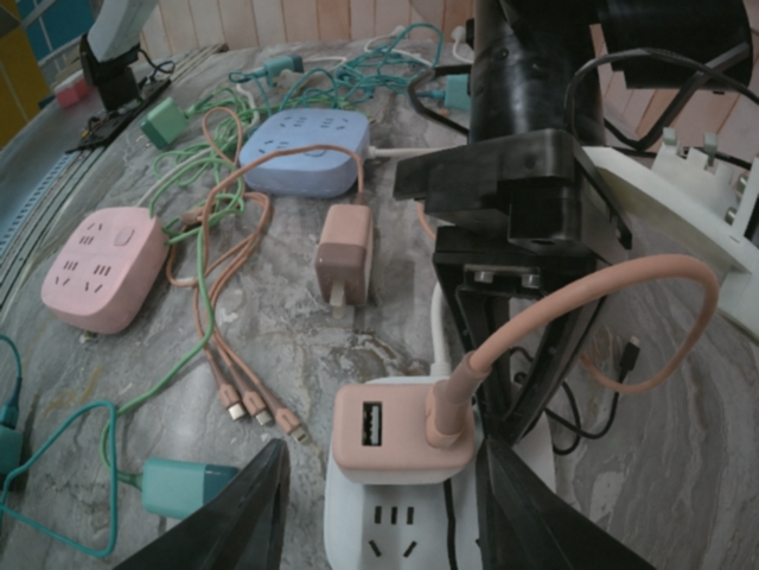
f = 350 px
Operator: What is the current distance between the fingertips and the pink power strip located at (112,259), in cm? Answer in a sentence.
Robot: Measured from the fingertips, the pink power strip located at (112,259) is 21.9 centimetres away.
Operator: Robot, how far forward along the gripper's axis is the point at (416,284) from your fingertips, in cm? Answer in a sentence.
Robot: Along the tool axis, the point at (416,284) sits beyond the tool tip by 13.1 centimetres.
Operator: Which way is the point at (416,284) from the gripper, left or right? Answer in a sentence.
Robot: With the gripper as reference, the point at (416,284) sits to the right.
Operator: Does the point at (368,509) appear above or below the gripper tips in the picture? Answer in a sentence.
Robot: The point at (368,509) appears below the gripper tips in the picture.
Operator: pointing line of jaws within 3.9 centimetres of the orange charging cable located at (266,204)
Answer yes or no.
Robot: no
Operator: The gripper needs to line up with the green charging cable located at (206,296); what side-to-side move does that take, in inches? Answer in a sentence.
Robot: Measured sideways from the fingers, the position of the green charging cable located at (206,296) is 3.6 inches left.
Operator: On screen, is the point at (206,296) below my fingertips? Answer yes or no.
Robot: No.
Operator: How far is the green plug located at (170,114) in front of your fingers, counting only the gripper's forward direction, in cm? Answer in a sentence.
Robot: Along the gripper's pointing direction, the green plug located at (170,114) lies ahead of the fingertips by 27.8 centimetres.
